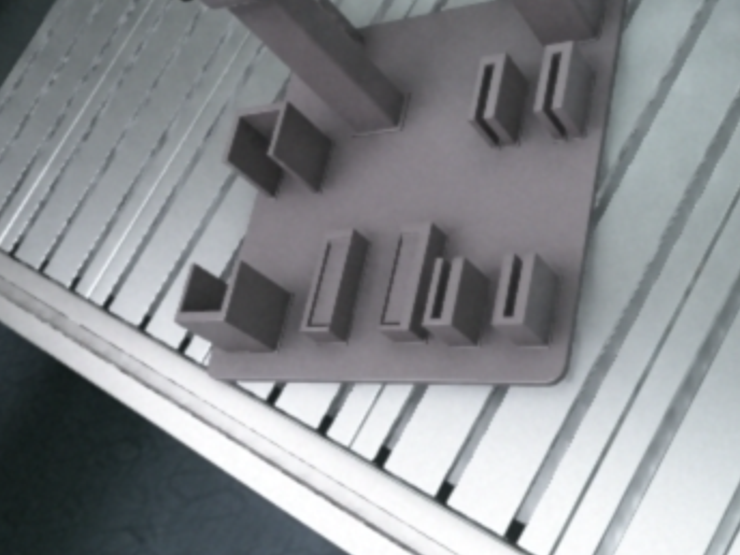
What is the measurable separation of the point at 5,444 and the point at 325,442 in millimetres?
1572

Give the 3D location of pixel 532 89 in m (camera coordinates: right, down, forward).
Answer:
(0.081, -0.094, 0.510)

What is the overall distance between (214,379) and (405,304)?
13.5cm

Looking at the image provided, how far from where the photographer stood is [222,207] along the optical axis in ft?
2.012

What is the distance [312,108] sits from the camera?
0.597m

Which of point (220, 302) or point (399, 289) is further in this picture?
point (220, 302)

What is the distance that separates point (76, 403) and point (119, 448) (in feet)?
0.535

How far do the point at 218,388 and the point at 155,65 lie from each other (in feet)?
0.887

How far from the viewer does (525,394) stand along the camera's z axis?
1.452 ft

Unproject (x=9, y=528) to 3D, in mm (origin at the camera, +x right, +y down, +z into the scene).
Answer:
(-618, 434, 1806)

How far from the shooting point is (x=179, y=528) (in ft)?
5.204

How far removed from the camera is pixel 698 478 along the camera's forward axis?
383mm

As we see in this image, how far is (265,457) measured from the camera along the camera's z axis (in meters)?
0.526

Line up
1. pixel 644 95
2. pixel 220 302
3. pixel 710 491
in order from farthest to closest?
pixel 220 302
pixel 644 95
pixel 710 491

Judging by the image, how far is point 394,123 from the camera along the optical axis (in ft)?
1.797

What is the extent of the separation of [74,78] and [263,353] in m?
0.338

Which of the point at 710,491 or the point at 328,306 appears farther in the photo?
the point at 328,306

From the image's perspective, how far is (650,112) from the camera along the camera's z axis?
1.584 feet

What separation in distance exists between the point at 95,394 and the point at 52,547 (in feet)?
0.878

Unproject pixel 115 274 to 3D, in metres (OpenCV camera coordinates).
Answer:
(-0.155, -0.001, 0.642)

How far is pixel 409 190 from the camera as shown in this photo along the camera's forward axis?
0.527 metres

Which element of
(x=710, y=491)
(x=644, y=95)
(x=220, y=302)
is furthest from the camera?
(x=220, y=302)
